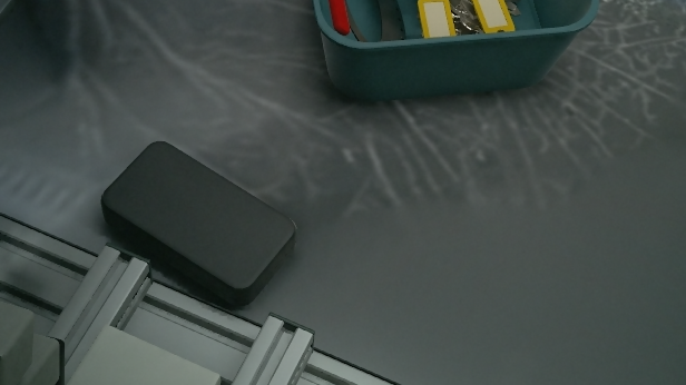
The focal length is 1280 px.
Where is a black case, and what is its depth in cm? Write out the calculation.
Pixel: (149, 207)
Edge pixels: (122, 171), (277, 272)
Size in pixels = sqrt((277 - 122)^2 + (272 - 171)^2) = 185 px
Actual size: about 11.8 cm
Distance from the camera = focal length * actual size / size in pixels = 1280 * 11.8 / 185 = 81.6 cm
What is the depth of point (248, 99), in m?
0.89
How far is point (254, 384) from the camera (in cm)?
74.5
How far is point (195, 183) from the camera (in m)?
0.81
